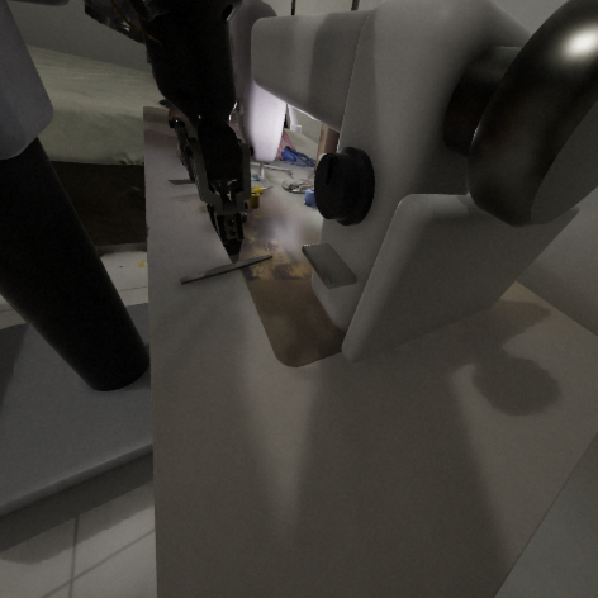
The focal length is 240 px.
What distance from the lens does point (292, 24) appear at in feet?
0.66

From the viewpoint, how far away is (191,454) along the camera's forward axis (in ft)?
0.54

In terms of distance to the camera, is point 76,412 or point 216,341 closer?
point 216,341

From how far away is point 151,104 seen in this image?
1128 mm

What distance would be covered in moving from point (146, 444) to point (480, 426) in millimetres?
675

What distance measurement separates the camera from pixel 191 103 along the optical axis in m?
0.16

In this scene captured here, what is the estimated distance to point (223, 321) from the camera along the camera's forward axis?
9.22 inches

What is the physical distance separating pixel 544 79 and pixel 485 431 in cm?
22.7

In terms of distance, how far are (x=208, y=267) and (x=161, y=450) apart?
0.17m

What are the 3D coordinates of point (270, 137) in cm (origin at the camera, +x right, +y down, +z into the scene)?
(-3.7, -28.4, 39.8)

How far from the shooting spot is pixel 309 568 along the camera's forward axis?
13.2cm

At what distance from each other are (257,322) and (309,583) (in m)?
0.17

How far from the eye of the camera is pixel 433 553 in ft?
0.44

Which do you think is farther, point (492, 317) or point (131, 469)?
point (131, 469)

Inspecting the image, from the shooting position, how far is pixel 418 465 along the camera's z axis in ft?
0.53

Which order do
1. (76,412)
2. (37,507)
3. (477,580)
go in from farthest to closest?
1. (76,412)
2. (37,507)
3. (477,580)

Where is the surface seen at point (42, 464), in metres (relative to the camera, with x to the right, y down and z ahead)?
(-0.477, 0.311, 0.599)

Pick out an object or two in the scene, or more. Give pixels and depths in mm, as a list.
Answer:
- metal tweezers (213, 273): 272 mm
- black dial (349, 180): 136 mm
